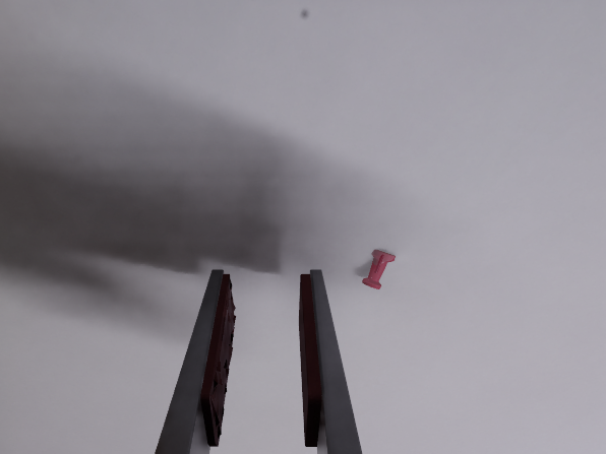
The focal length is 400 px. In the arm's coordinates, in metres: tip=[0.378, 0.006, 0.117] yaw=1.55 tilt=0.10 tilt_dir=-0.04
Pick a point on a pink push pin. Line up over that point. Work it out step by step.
Pink push pin: at (379, 268)
Going straight down, the gripper lands at: (268, 255)
Error right in the image ≈ 0.039 m
Error up in the image ≈ -0.003 m
Image right, in the arm's axes = (cos(yaw), sin(yaw)) = (cos(1.55), sin(1.55)) = (0.021, 1.000)
Image up, in the arm's axes = (-sin(yaw), cos(yaw)) = (-1.000, 0.021)
Move = error right × image right + error up × image up = 0.039 × (0.021, 1.000) + (-0.003) × (-1.000, 0.021) = (0.004, 0.039) m
Goal = tip + move = (0.378, 0.006) + (0.004, 0.039) = (0.382, 0.045) m
Distance to move = √(0.004² + 0.039²) = 0.039 m
Already lined up (within 0.02 m)? 0.039 ≥ 0.02, so no
